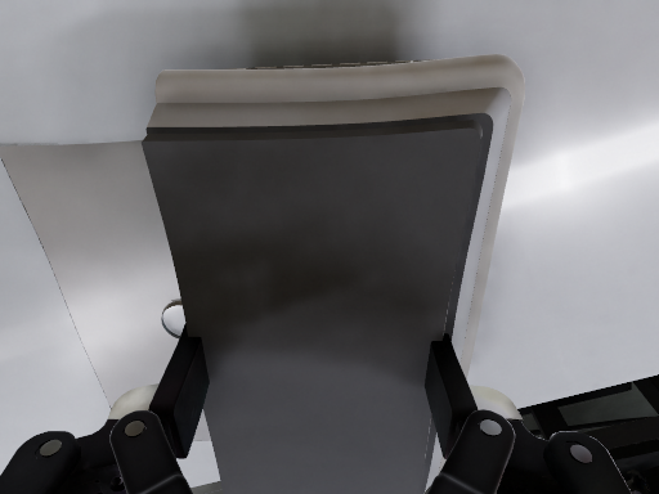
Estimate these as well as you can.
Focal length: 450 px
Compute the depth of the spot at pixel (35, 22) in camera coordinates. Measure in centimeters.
~14.0 cm
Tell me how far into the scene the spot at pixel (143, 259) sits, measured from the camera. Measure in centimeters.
~18.7 cm
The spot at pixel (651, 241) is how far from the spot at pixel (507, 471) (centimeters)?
~13.7 cm
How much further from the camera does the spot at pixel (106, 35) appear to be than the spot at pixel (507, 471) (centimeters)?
~3.4 cm
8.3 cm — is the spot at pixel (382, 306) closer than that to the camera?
nope
